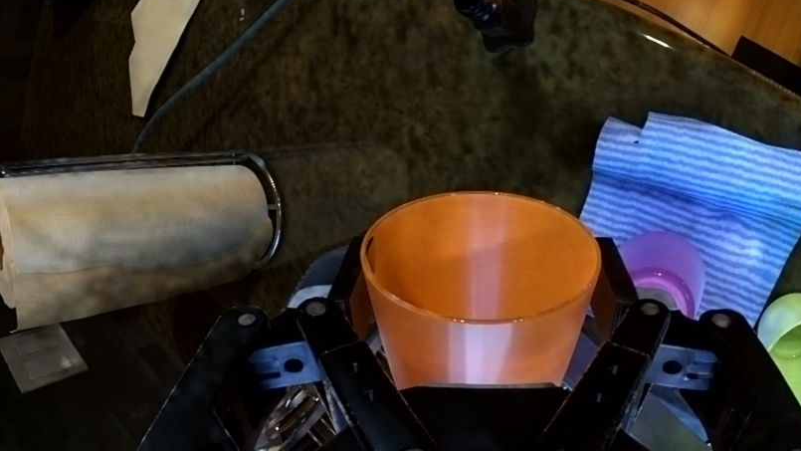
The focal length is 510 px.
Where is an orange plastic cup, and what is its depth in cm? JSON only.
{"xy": [438, 265], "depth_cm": 20.0}
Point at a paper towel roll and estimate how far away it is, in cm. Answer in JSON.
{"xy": [77, 263], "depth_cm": 29.9}
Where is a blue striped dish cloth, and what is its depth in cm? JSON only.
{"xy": [649, 175], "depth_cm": 33.2}
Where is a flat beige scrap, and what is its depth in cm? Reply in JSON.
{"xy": [177, 6], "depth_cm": 55.1}
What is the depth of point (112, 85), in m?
0.64
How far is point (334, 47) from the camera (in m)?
0.46
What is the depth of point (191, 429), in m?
0.08
